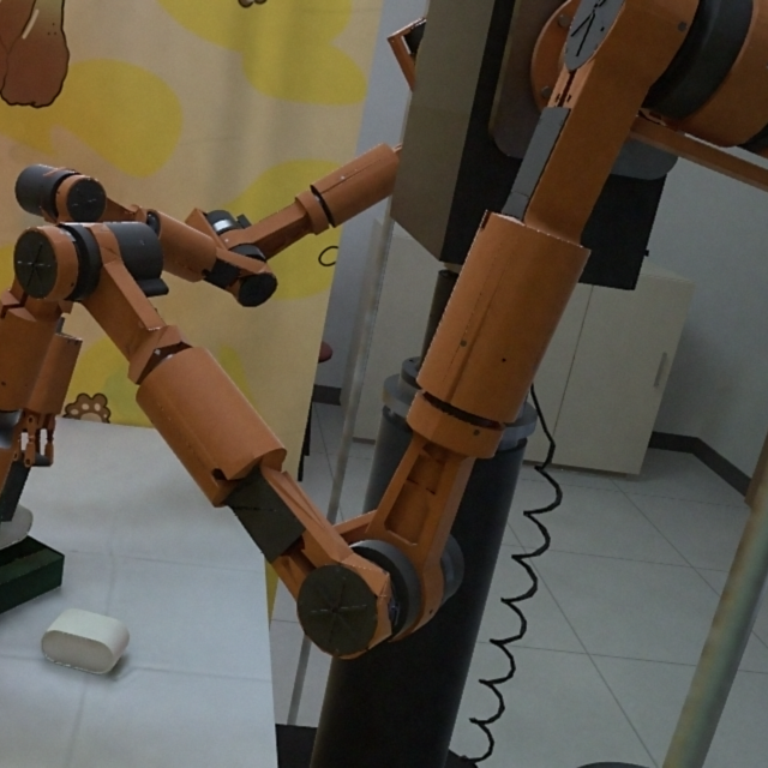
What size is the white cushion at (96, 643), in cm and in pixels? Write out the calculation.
True size ~ 7.5 cm
Endpoints: (46, 631), (123, 651)
Apparent size = sqrt((123 - 46)**2 + (651 - 631)**2) = 80 px
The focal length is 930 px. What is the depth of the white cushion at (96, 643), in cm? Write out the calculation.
Depth = focal length * true size / apparent size = 930 * 7.5 / 80 = 87.2 cm
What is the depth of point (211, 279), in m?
1.14
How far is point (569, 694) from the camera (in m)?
2.31
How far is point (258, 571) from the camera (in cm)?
113.4
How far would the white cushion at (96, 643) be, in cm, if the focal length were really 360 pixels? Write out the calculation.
Depth = focal length * true size / apparent size = 360 * 7.5 / 80 = 33.8 cm
